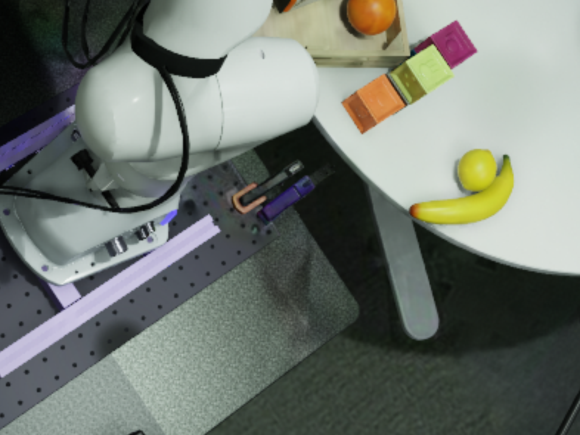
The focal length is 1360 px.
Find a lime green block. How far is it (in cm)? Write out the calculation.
Pixel: (428, 65)
Edge pixels: (400, 88), (444, 59)
Apparent span = √((444 - 400)² + (88 - 59)²) = 53 px
True span ≈ 7.4 cm
Distance from the camera = focal length · true span / apparent span = 1360 · 7.4 / 53 = 189.9 cm
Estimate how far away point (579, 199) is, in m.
2.022
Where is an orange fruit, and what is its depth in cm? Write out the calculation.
Pixel: (380, 8)
Edge pixels: (347, 10), (395, 10)
Apparent span = 395 - 347 = 48 px
True span ≈ 6.7 cm
Distance from the camera = focal length · true span / apparent span = 1360 · 6.7 / 48 = 189.8 cm
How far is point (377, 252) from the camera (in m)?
2.692
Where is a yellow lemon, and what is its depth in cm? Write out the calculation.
Pixel: (483, 168)
Edge pixels: (477, 148), (477, 191)
Apparent span = 191 - 148 = 43 px
True span ≈ 6.0 cm
Distance from the camera = focal length · true span / apparent span = 1360 · 6.0 / 43 = 189.8 cm
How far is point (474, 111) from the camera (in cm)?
199.3
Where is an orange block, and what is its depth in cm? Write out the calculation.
Pixel: (365, 102)
Edge pixels: (351, 118), (393, 89)
Apparent span = √((393 - 351)² + (118 - 89)²) = 51 px
True span ≈ 7.3 cm
Distance from the camera = focal length · true span / apparent span = 1360 · 7.3 / 51 = 194.7 cm
